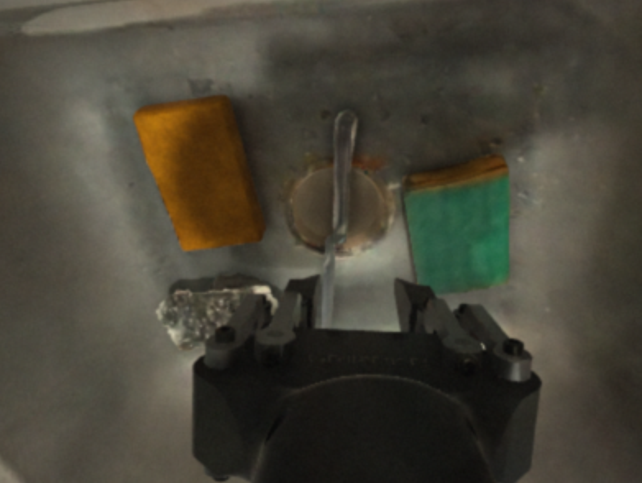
- Tell me by how much the point at (x=169, y=288) is farther from the camera than the point at (x=547, y=66). Use cm. Tell me briefly.
- Around 12.9 centimeters deeper.
- Tell me by how much the point at (x=565, y=304) is farther from the camera than the long metallic rod at (x=343, y=145). Use cm. Tell me briefly.
- Around 5.1 centimeters deeper.
- Tell me by how much the point at (x=352, y=245) is farther from the camera than the point at (x=265, y=472). Use cm. Tell me briefly.
- Around 28.1 centimeters deeper.
- If I'm looking through this camera, how far away is the yellow-orange sponge at (x=186, y=165)? Use cm. Tell me briefly.
- Approximately 30.5 centimeters.
